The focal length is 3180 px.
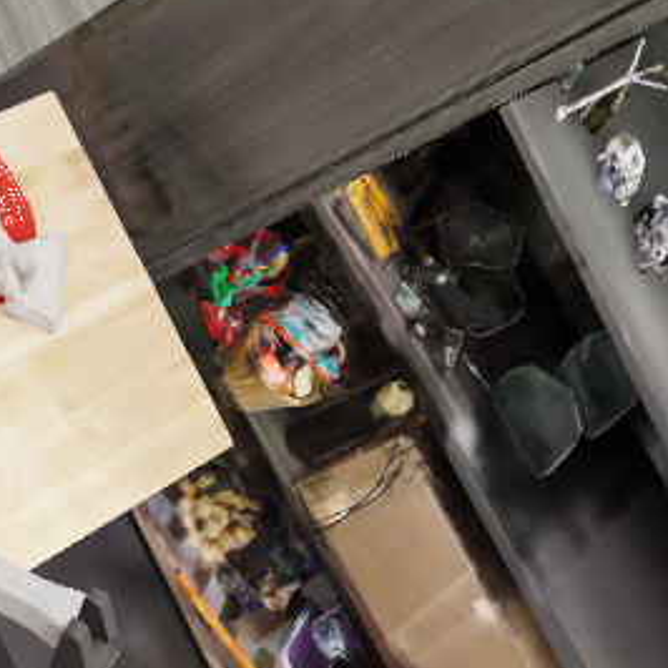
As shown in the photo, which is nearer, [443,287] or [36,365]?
[36,365]

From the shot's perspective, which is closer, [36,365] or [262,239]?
[36,365]

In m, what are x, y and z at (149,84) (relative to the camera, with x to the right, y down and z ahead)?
(-0.285, -0.387, 4.913)

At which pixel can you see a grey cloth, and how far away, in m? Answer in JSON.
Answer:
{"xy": [41, 272], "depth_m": 4.518}

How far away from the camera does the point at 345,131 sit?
477.5 centimetres

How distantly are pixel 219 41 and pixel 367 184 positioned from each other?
1.040ft

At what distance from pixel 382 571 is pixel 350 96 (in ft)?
2.73

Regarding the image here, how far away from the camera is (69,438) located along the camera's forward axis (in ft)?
14.78

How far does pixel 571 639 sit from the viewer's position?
15.963 feet

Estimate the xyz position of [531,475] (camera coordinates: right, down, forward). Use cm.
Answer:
(30.5, 22.0, 495.6)

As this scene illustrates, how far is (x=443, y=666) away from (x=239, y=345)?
0.61 metres

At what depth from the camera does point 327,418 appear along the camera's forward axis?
518.6 cm

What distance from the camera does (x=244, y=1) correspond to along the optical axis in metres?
4.75

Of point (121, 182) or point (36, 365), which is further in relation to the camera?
point (121, 182)

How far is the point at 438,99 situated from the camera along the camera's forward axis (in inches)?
183.81

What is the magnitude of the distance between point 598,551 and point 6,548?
1.08 metres

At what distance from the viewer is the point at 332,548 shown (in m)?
5.18

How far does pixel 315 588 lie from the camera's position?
568.3 cm
